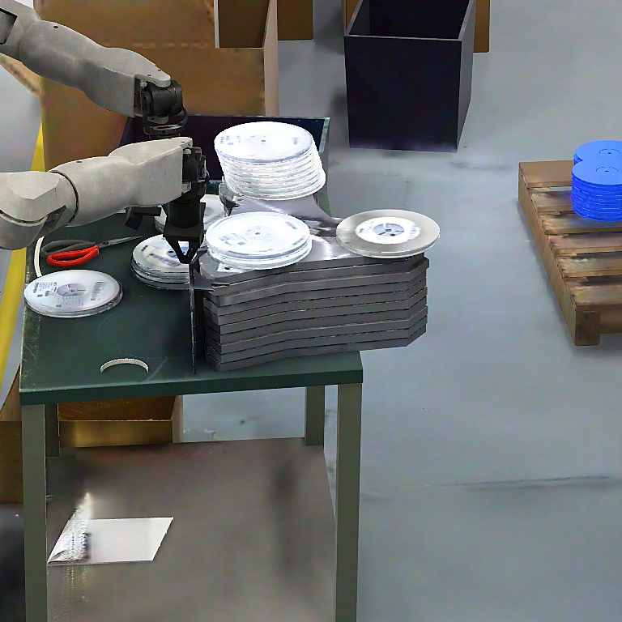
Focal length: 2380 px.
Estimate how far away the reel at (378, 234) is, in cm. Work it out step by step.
True span ≈ 17.7 cm
Edges: (336, 234), (439, 234)
Span in the image = 439 − 336 = 103 px
Distance = focal length × true span ÷ span in the image = 2380 × 17.7 ÷ 103 = 409.0 cm
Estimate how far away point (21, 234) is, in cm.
378.4
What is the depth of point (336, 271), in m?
4.034
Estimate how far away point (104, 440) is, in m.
4.972
